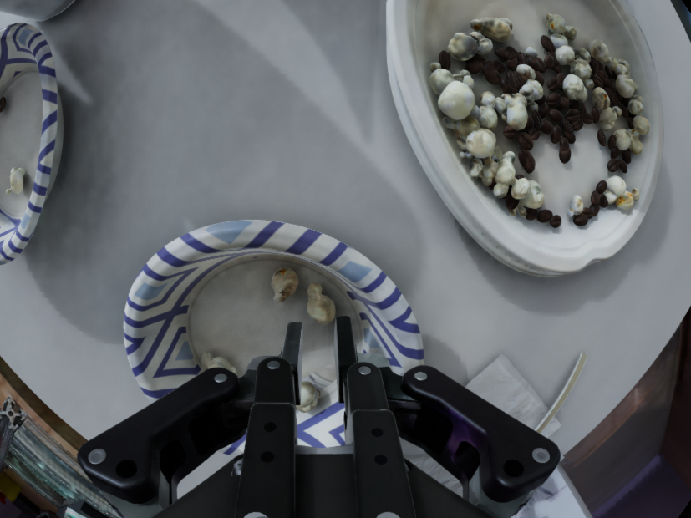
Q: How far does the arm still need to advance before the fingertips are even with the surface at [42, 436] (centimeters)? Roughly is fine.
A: 3 cm
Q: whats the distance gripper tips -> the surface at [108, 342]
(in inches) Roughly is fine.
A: 6 in
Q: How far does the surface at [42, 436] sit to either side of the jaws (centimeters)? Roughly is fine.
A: Left 36 cm
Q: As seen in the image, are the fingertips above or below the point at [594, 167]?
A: Below
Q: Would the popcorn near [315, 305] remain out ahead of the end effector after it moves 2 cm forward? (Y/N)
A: N
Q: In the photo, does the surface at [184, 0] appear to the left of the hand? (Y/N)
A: Y
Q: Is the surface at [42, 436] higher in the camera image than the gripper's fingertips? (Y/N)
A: N
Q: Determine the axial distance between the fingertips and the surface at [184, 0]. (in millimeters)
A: 21 mm
